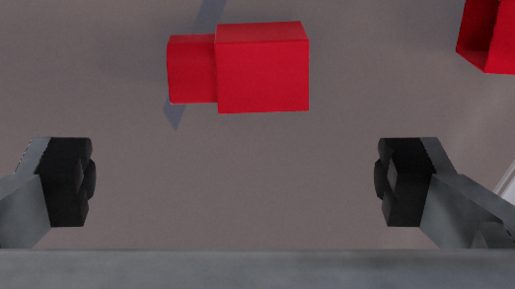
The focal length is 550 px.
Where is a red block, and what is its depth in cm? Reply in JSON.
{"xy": [203, 70], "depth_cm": 22.5}
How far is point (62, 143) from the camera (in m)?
0.142
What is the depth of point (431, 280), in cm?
9.4
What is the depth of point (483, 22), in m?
0.247
